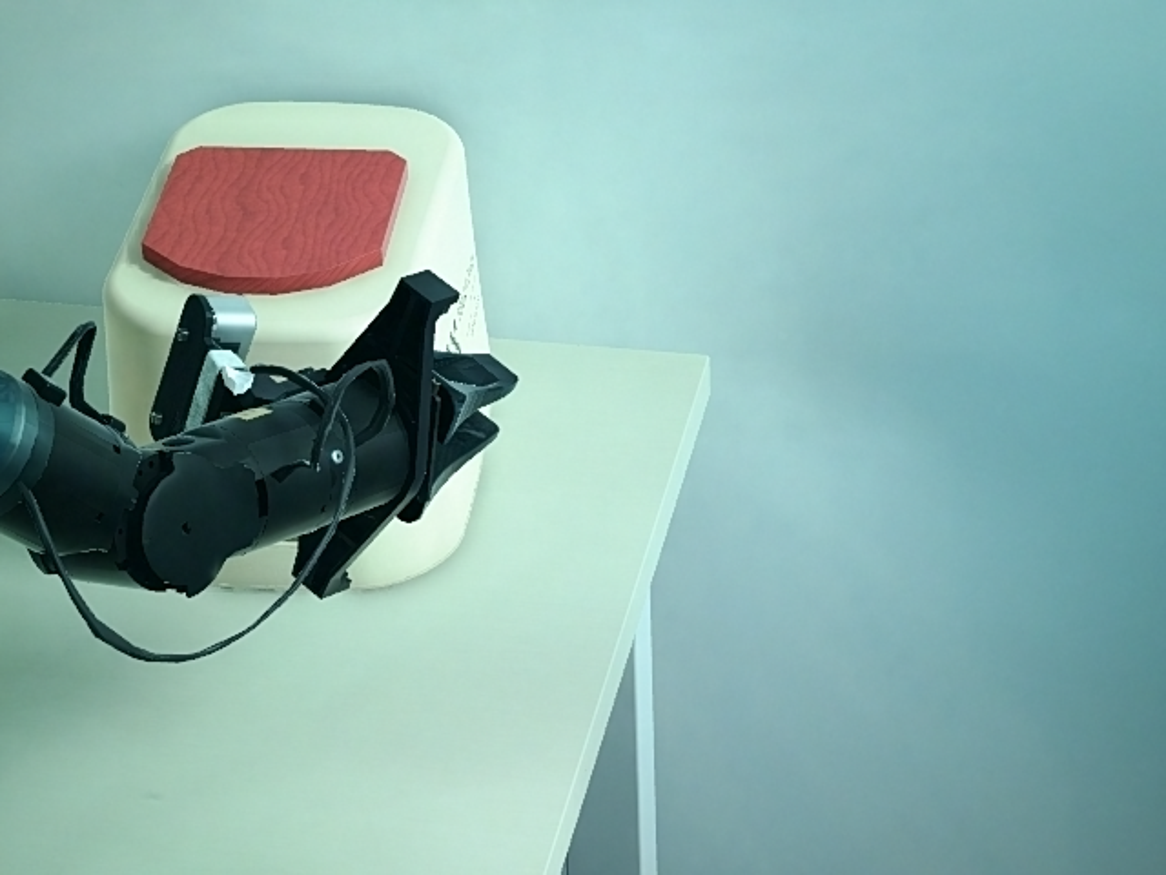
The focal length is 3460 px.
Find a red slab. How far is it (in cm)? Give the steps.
Position in the image: (285, 234)
Endpoints: (151, 218), (395, 224)
Apparent size = sqrt((395 - 151)^2 + (224 - 218)^2) = 244 px
Real size: about 12.1 cm
Distance from the camera = focal length * real size / apparent size = 3460 * 12.1 / 244 = 171.6 cm
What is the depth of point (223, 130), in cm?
179.1
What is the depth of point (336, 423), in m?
1.465
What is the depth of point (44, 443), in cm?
132.6
